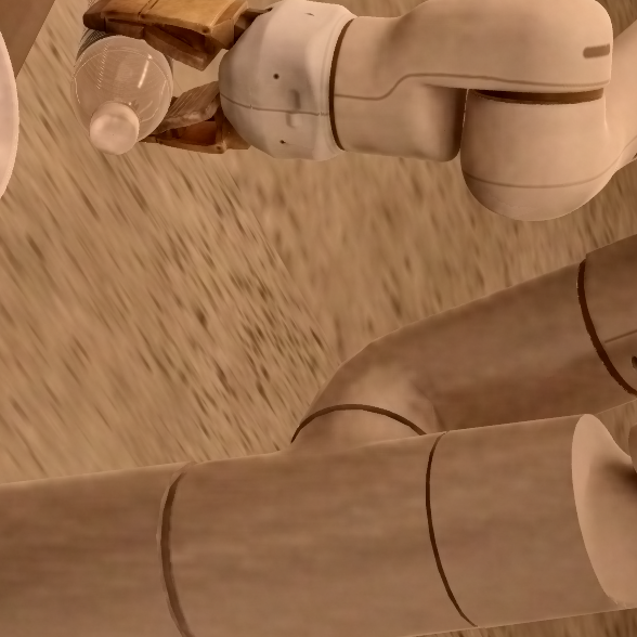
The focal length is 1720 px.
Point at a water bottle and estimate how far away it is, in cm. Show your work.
Position in the image: (145, 77)
Edges: (71, 75), (171, 99)
Apparent span = √((171 − 71)² + (99 − 75)²) = 103 px
Actual span ≈ 6.2 cm
Distance = focal length × actual span ÷ apparent span = 1720 × 6.2 ÷ 103 = 103.5 cm
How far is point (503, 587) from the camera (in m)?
1.176
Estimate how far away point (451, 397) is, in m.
1.337
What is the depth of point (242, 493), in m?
1.290
